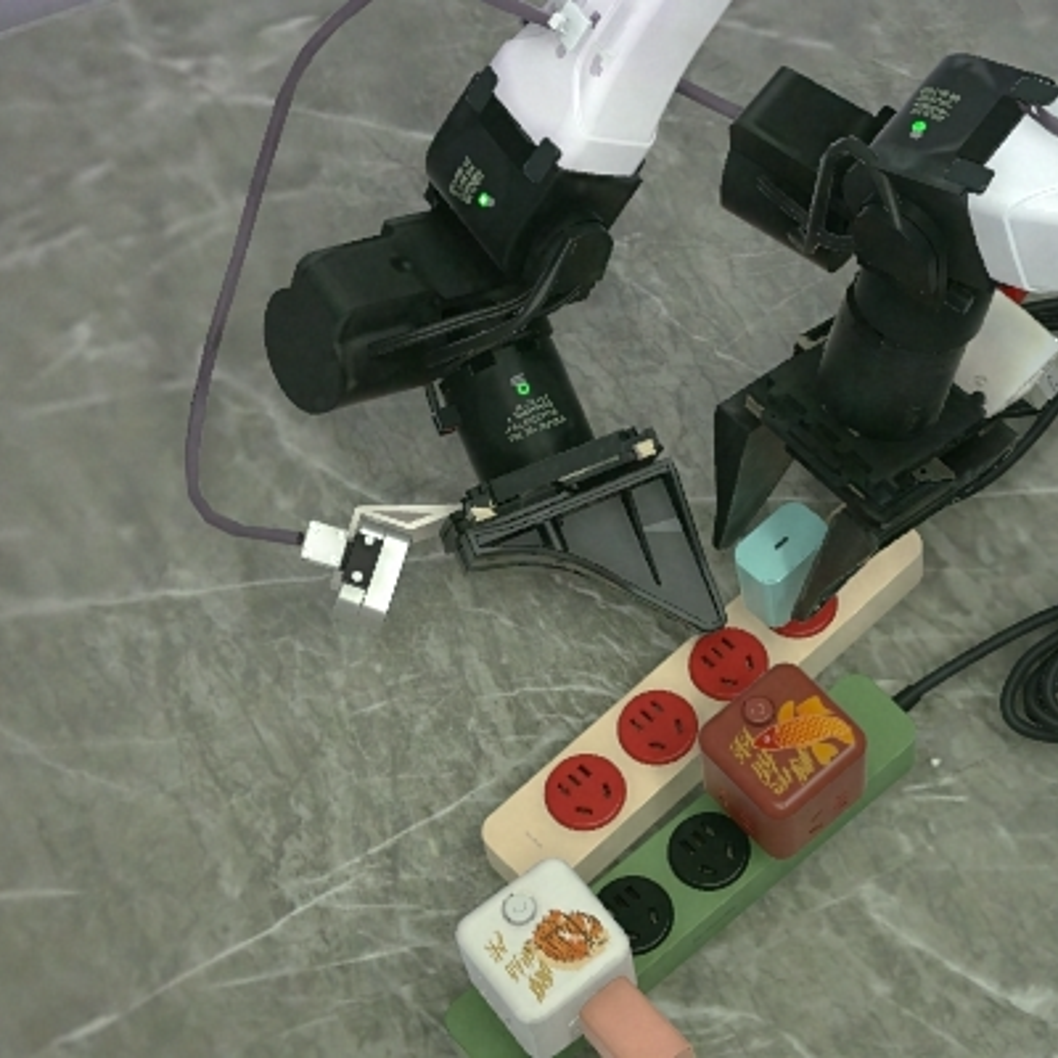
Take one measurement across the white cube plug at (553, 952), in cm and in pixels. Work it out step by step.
Real span ≈ 6.5 cm
Edge pixels: (489, 1002), (607, 910)
Apparent span = sqrt((607 - 489)^2 + (1002 - 910)^2) = 150 px
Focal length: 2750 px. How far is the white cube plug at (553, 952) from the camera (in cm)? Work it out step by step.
Depth = focal length * real span / apparent span = 2750 * 6.5 / 150 = 119.2 cm
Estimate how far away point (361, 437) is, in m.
1.368
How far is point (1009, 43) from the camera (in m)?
1.470
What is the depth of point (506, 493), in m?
1.206
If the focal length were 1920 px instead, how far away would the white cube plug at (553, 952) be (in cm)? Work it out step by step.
Depth = focal length * real span / apparent span = 1920 * 6.5 / 150 = 83.2 cm
